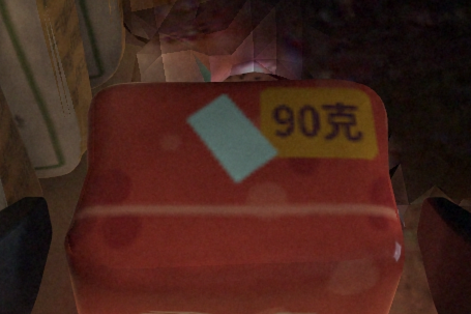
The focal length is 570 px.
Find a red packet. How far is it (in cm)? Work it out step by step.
Position in the image: (181, 270)
Edge pixels: (70, 220), (399, 220)
Size in pixels = 399 - 70 = 329 px
True size ≈ 6.1 cm
Depth = focal length × true size / size in pixels = 570 × 6.1 / 329 = 10.6 cm
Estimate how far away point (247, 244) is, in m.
0.103
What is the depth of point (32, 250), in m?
0.114
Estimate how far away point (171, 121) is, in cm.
11.8
